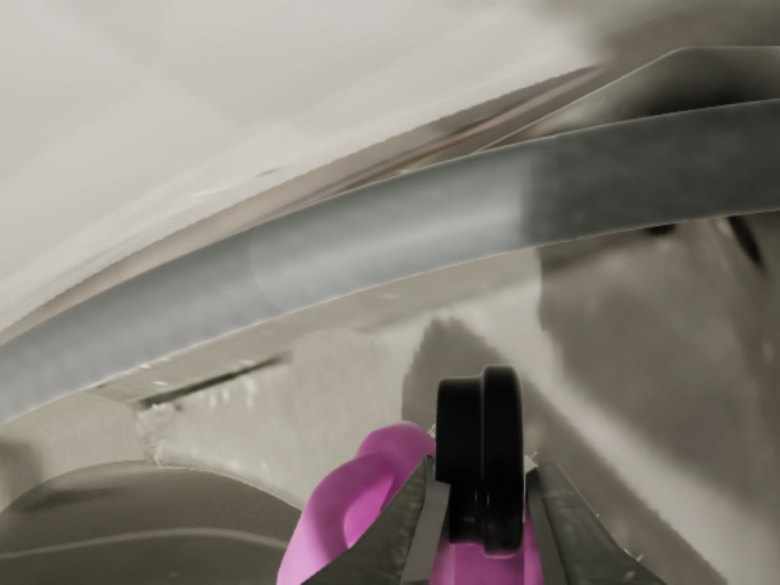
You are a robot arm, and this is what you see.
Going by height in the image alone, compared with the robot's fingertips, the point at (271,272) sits higher.
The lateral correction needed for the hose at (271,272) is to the left.
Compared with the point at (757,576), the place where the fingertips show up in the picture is higher.
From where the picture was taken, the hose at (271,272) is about 14.0cm away.
